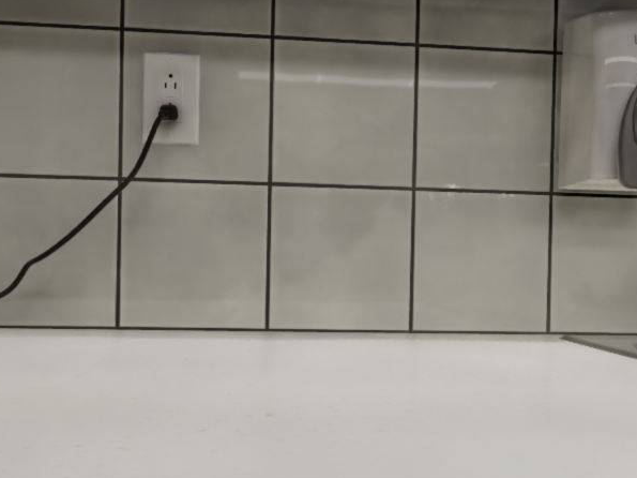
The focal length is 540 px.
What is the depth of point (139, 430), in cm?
29.7
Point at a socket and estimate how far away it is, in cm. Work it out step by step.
Pixel: (188, 78)
Edge pixels: (142, 98), (200, 99)
Span in the image = √((200 - 142)² + (99 - 98)²) = 58 px
Physical span ≈ 7.6 cm
Depth = focal length × physical span / span in the image = 540 × 7.6 / 58 = 70.8 cm
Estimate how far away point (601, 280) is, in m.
0.787
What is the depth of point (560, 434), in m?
0.306
